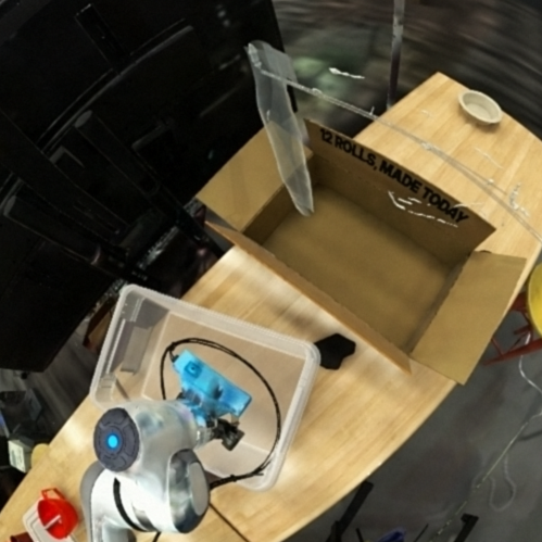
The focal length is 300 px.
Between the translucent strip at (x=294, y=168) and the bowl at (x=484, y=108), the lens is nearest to the translucent strip.
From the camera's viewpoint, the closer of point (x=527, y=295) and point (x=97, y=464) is point (x=97, y=464).
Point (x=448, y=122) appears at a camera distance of 29 inches.
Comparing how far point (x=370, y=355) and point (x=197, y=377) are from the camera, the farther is point (x=370, y=355).
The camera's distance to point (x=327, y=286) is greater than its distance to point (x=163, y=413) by 13 inches.
